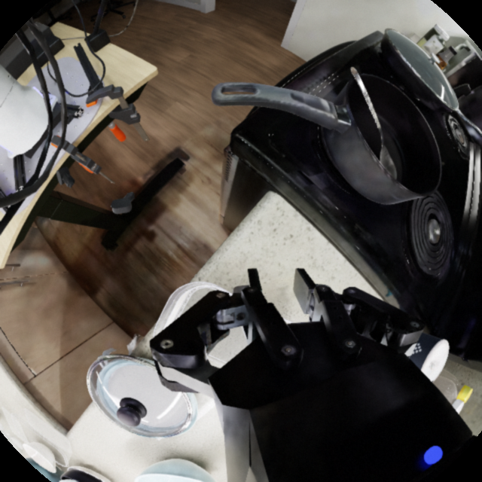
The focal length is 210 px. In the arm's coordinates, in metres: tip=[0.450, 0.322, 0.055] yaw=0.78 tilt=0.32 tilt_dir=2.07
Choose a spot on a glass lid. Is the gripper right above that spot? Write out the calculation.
Glass lid: pixel (148, 401)
Going straight down, the gripper lands at: (249, 267)
Gap right in the image ≈ -0.161 m
Gap up in the image ≈ -0.220 m
Image right, in the arm's axes = (cos(yaw), sin(yaw)) = (cos(0.78), sin(0.78)) = (0.711, 0.703)
Image up, in the arm's axes = (-sin(yaw), cos(yaw)) = (-0.703, 0.711)
Move = gap right × image right + gap up × image up = -0.161 × (0.711, 0.703) + (-0.220) × (-0.703, 0.711) = (0.040, -0.270) m
Goal = tip + move = (0.450, 0.322) + (0.040, -0.270) = (0.490, 0.052) m
Distance to move = √(0.040² + (-0.270)²) = 0.273 m
Lined up (within 0.02 m)? 0.273 ≥ 0.02, so no
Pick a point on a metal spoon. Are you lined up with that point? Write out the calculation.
Metal spoon: pixel (384, 161)
Going straight down, the gripper lands at: (249, 267)
Gap right in the image ≈ 0.211 m
Gap up in the image ≈ 0.168 m
Image right, in the arm's axes = (cos(yaw), sin(yaw)) = (cos(0.78), sin(0.78)) = (0.711, 0.703)
Image up, in the arm's axes = (-sin(yaw), cos(yaw)) = (-0.703, 0.711)
Move = gap right × image right + gap up × image up = 0.211 × (0.711, 0.703) + 0.168 × (-0.703, 0.711) = (0.032, 0.268) m
Goal = tip + move = (0.450, 0.322) + (0.032, 0.268) = (0.482, 0.590) m
Distance to move = √(0.032² + 0.268²) = 0.270 m
Lined up (within 0.02 m)? 0.270 ≥ 0.02, so no
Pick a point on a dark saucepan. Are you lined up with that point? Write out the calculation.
Dark saucepan: pixel (417, 173)
Going straight down, the gripper lands at: (249, 267)
Gap right in the image ≈ 0.273 m
Gap up in the image ≈ 0.152 m
Image right, in the arm's axes = (cos(yaw), sin(yaw)) = (cos(0.78), sin(0.78)) = (0.711, 0.703)
Image up, in the arm's axes = (-sin(yaw), cos(yaw)) = (-0.703, 0.711)
Move = gap right × image right + gap up × image up = 0.273 × (0.711, 0.703) + 0.152 × (-0.703, 0.711) = (0.087, 0.300) m
Goal = tip + move = (0.450, 0.322) + (0.087, 0.300) = (0.537, 0.622) m
Distance to move = √(0.087² + 0.300²) = 0.312 m
Lined up (within 0.02 m)? 0.312 ≥ 0.02, so no
